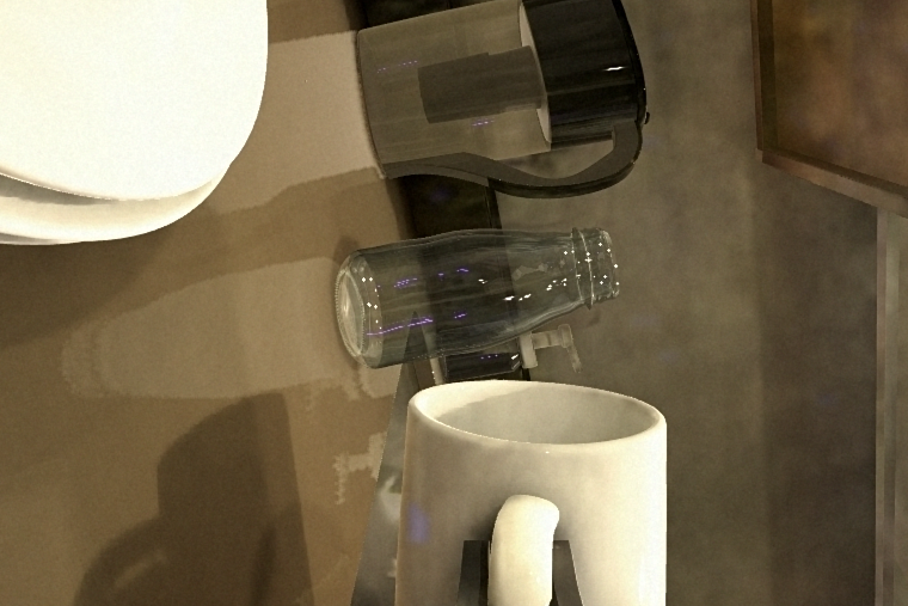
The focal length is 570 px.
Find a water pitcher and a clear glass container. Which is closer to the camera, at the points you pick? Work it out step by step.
Water pitcher: pixel (443, 85), depth ≈ 52.0 cm
Clear glass container: pixel (412, 311), depth ≈ 32.2 cm
Comparison: 32.2 < 52.0
Closer: clear glass container
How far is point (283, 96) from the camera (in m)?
0.314
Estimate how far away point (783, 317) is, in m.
0.797
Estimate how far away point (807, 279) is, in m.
0.782
